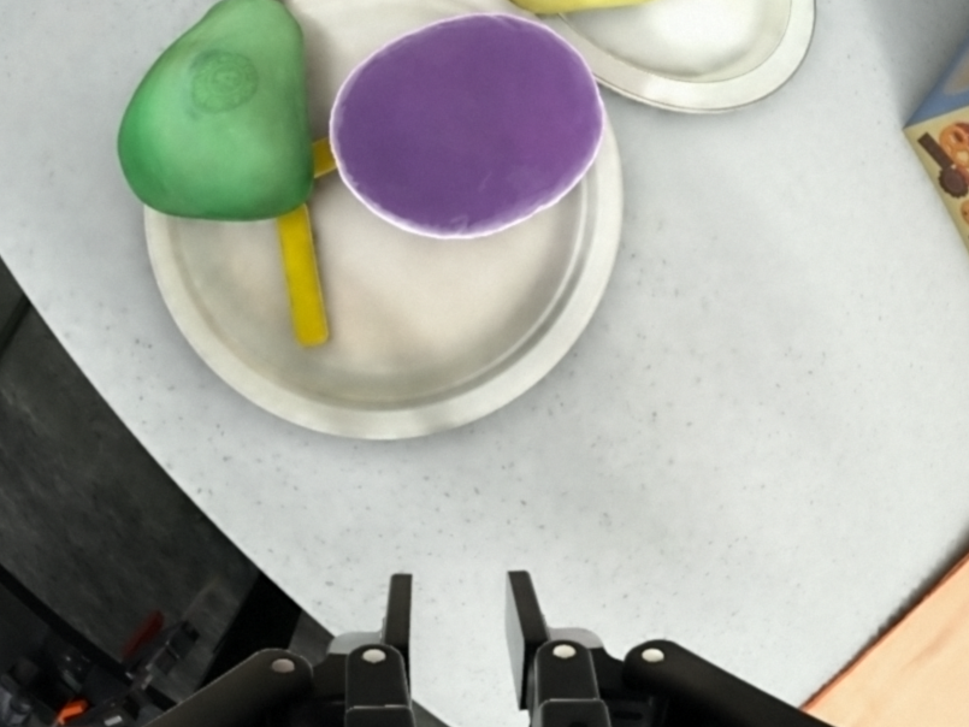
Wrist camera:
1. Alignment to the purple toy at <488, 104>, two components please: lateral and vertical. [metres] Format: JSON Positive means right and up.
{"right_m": 0.008, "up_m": 0.141}
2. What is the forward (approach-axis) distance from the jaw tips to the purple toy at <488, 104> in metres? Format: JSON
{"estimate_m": 0.011}
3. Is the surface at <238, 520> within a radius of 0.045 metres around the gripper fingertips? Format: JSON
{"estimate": false}
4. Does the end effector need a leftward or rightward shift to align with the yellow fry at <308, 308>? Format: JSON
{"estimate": "left"}
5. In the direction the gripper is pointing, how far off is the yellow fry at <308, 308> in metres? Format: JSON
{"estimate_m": 0.058}
